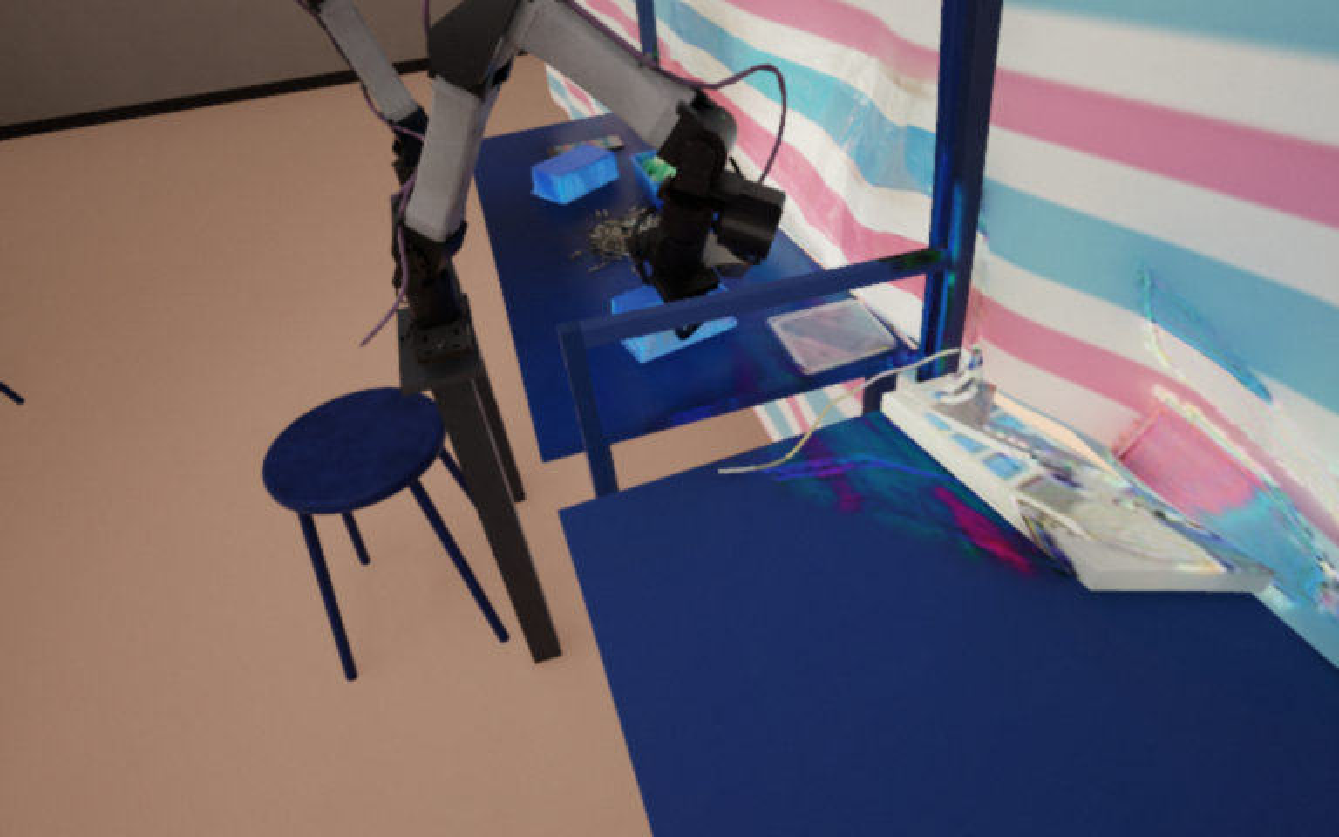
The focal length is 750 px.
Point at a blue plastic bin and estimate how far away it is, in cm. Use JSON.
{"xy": [583, 176], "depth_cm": 135.9}
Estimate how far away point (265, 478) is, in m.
1.28
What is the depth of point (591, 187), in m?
1.38
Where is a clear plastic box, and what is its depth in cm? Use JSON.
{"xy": [830, 328], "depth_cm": 95.5}
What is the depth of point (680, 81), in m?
0.74
